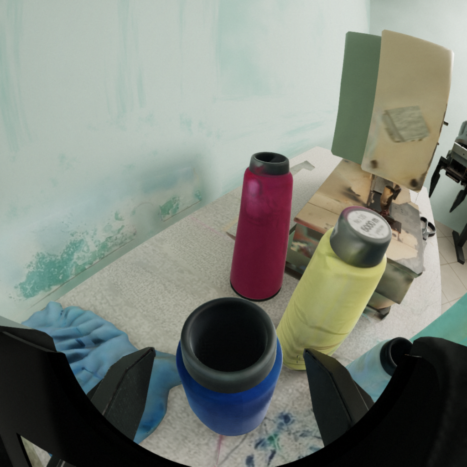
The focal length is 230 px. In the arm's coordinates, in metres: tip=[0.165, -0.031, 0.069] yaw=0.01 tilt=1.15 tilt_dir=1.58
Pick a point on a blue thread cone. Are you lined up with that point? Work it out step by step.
Blue thread cone: at (228, 347)
Spot straight below the gripper: (229, 365)
Offset right in the image ≈ 0.000 m
Offset up in the image ≈ 0.011 m
Image right, in the arm's axes = (cos(yaw), sin(yaw)) = (cos(0.01), sin(0.01)) = (1.000, 0.010)
Image up, in the arm's axes = (-sin(yaw), cos(yaw)) = (-0.010, 1.000)
Move = offset right × image right + offset up × image up = 0.000 × (1.000, 0.010) + 0.011 × (-0.010, 1.000) = (0.000, 0.011) m
Target = tip + move = (0.165, -0.031) + (0.000, 0.011) = (0.165, -0.020) m
Length of the move = √(0.000² + 0.011²) = 0.011 m
Lined up (within 0.02 m)? 0.011 < 0.02, so yes
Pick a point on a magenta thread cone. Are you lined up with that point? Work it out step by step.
Magenta thread cone: at (258, 202)
Spot straight below the gripper: (229, 365)
Offset right in the image ≈ 0.025 m
Offset up in the image ≈ 0.135 m
Image right, in the arm's axes = (cos(yaw), sin(yaw)) = (cos(0.01), sin(0.01)) = (1.000, 0.010)
Image up, in the arm's axes = (-sin(yaw), cos(yaw)) = (-0.010, 1.000)
Move = offset right × image right + offset up × image up = 0.025 × (1.000, 0.010) + 0.135 × (-0.010, 1.000) = (0.024, 0.135) m
Target = tip + move = (0.165, -0.031) + (0.024, 0.135) = (0.189, 0.104) m
Length of the move = √(0.024² + 0.135²) = 0.137 m
Lined up (within 0.02 m)? 0.137 ≥ 0.02, so no
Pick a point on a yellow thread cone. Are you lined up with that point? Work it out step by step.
Yellow thread cone: at (355, 253)
Spot straight below the gripper: (229, 365)
Offset right in the image ≈ 0.069 m
Offset up in the image ≈ 0.041 m
Image right, in the arm's axes = (cos(yaw), sin(yaw)) = (cos(0.01), sin(0.01)) = (1.000, 0.010)
Image up, in the arm's axes = (-sin(yaw), cos(yaw)) = (-0.010, 1.000)
Move = offset right × image right + offset up × image up = 0.069 × (1.000, 0.010) + 0.041 × (-0.010, 1.000) = (0.069, 0.042) m
Target = tip + move = (0.165, -0.031) + (0.069, 0.042) = (0.234, 0.011) m
Length of the move = √(0.069² + 0.042²) = 0.081 m
Lined up (within 0.02 m)? 0.081 ≥ 0.02, so no
